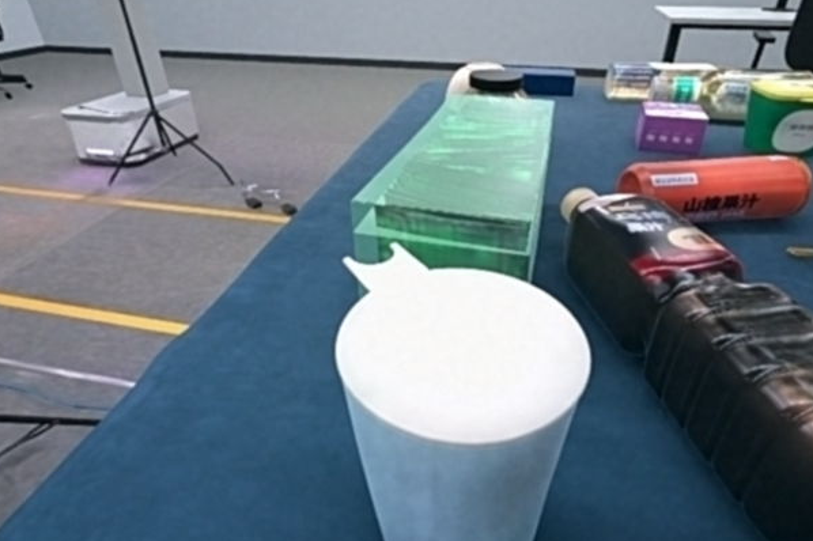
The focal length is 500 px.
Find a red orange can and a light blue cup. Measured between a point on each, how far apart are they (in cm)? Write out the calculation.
Red orange can: at (694, 188), depth ~ 41.3 cm
Light blue cup: at (483, 496), depth ~ 14.2 cm
Offset across the image ~ 24.4 cm
Depth offset = 41.3 - 14.2 = 27.1 cm
Distance = sqrt(offset across the image**2 + depth offset**2) = sqrt(24.4**2 + 27.1**2) = 36.5 cm
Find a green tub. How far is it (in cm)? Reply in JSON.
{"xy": [774, 121], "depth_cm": 56.8}
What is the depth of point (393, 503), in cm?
15.7
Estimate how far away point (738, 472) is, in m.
0.21
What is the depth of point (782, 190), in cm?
42.2
